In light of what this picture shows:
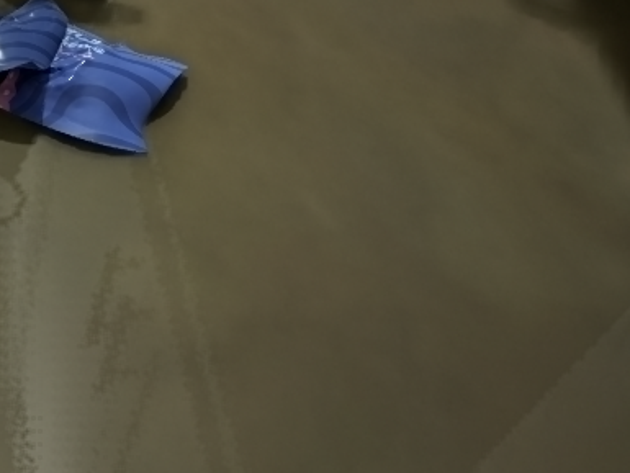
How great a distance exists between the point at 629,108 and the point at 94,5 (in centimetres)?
30.5

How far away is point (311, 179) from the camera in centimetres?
55.8

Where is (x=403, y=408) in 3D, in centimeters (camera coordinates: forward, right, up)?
(49.1, 3.8, -7.3)

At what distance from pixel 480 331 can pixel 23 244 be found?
20.7cm

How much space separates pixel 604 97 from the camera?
2.190ft

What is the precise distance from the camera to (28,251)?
1.588 feet

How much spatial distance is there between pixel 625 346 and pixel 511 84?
0.173 m

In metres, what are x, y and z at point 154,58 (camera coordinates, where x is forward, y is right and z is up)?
(0.566, -0.078, 0.086)

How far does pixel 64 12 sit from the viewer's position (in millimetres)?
579

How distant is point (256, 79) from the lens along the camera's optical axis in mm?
590

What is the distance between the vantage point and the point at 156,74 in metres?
0.547

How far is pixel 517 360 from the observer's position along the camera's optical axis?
1.726 ft

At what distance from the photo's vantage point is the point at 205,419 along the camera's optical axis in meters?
0.459

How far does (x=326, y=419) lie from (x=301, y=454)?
0.068ft

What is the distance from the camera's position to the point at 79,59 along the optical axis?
0.528 m

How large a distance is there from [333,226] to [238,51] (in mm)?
116

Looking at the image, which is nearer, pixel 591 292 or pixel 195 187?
pixel 195 187

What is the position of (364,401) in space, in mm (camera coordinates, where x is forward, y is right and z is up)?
(487, 21, -70)

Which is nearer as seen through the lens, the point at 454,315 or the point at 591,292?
the point at 454,315

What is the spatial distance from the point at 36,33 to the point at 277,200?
13.2 cm
